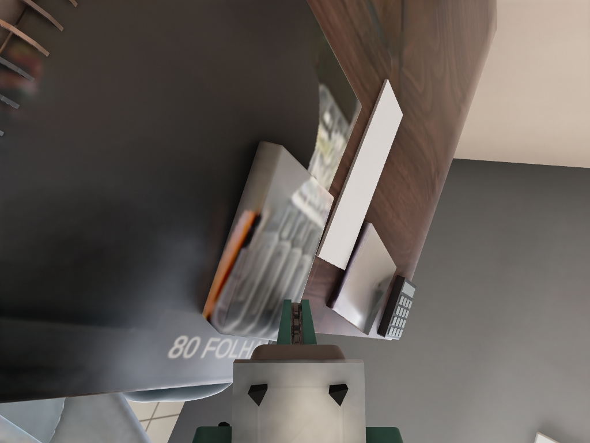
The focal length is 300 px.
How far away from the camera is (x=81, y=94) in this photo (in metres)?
0.09

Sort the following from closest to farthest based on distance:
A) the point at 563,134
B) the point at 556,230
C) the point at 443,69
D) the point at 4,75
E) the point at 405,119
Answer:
1. the point at 4,75
2. the point at 405,119
3. the point at 443,69
4. the point at 563,134
5. the point at 556,230

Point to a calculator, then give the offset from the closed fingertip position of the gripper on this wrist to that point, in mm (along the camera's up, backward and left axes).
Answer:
(390, 316), offset (-72, -230, -125)

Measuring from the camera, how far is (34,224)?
91 millimetres

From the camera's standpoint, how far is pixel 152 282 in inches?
4.86

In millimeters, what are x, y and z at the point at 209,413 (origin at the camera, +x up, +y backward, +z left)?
(-773, -1195, 345)

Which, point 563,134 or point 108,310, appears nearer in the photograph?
point 108,310

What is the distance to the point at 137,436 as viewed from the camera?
1.522ft

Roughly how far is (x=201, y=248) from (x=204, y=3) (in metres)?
0.10

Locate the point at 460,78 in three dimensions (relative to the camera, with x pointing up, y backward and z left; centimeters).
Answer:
(21.1, -43.8, -24.4)

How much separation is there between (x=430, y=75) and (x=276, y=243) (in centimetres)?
31.7

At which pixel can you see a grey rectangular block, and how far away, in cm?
[253,310], 14.9 cm

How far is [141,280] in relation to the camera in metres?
0.12

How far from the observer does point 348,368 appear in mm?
61

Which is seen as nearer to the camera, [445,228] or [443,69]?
[443,69]

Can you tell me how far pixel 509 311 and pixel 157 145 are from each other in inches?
37.75

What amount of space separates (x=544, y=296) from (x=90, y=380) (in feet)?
3.21

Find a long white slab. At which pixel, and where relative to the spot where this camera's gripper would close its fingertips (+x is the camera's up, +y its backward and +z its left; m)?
(353, 207), offset (0.066, -0.106, -0.052)

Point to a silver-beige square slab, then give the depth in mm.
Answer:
[360, 290], 306 mm

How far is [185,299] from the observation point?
0.450ft

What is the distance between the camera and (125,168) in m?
0.11
